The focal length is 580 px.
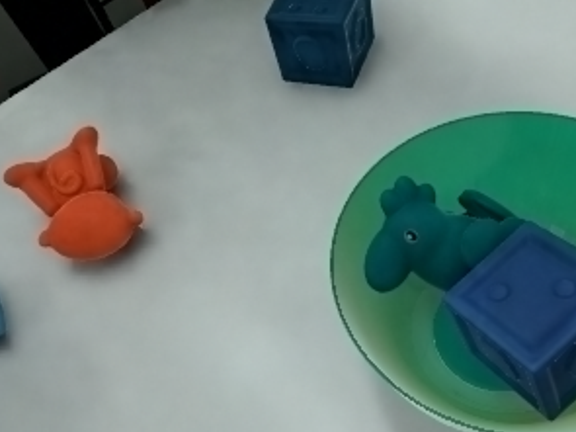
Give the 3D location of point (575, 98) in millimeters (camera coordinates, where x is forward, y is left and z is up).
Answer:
(373, -183, 73)

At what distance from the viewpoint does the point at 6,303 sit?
0.377 meters

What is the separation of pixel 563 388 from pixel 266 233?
19.3cm

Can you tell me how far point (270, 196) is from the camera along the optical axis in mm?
381

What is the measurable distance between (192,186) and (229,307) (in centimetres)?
10.1

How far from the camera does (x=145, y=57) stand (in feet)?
1.621

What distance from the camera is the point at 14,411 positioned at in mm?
329

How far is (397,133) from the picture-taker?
0.388 meters

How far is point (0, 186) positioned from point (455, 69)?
1.117 feet

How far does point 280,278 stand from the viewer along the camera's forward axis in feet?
1.124

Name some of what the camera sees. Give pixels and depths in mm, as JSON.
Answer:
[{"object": "blue block", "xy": [504, 303], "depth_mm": 236}, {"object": "dark blue cube", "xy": [323, 45], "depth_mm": 401}, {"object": "dark teal toy animal", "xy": [405, 243], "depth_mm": 262}]

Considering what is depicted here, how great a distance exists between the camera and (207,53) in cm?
47.9

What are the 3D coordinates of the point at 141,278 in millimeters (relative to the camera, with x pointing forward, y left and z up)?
(365, 92, -41)

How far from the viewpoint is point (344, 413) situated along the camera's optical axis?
0.940 ft

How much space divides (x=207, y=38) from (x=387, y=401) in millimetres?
334
